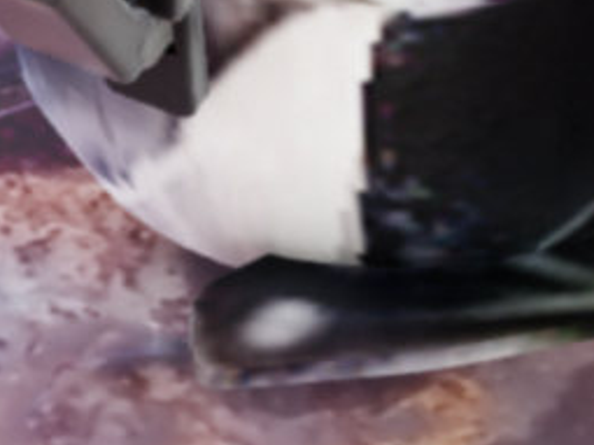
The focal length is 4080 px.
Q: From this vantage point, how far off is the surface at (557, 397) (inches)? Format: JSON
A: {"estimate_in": 35.9}
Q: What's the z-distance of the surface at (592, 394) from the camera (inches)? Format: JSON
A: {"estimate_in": 35.9}
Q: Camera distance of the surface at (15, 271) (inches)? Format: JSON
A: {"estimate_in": 36.8}
